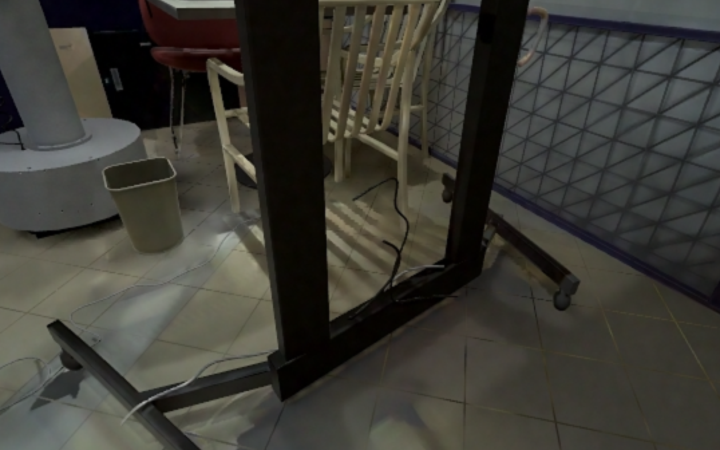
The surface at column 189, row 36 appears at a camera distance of 2.10 m.
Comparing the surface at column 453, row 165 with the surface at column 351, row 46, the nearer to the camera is the surface at column 351, row 46.
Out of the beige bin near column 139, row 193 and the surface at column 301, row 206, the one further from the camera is the beige bin near column 139, row 193.
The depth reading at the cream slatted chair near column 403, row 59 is 1.16 m.
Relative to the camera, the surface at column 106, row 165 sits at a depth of 1.39 m.
